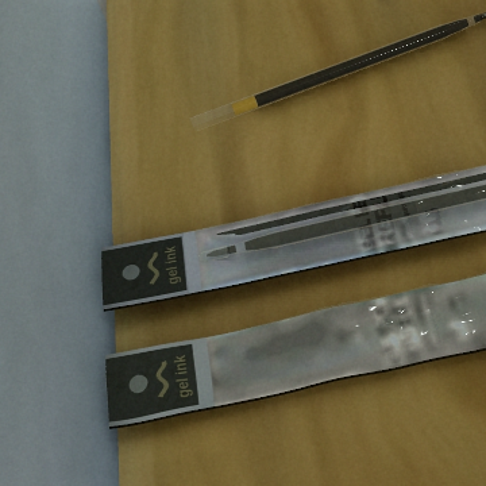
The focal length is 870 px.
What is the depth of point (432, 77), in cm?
33.2
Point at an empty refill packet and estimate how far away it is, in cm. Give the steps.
Location: (427, 313)
Edge pixels: (366, 298), (383, 372)
Apparent size = sqrt((383 - 366)^2 + (372 - 298)^2) = 76 px
Real size ≈ 2.6 cm
Distance from the camera = focal length * real size / apparent size = 870 * 2.6 / 76 = 29.8 cm
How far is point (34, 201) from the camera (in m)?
0.251
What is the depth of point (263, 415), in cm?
27.4
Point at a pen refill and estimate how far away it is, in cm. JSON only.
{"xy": [216, 116], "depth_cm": 33.6}
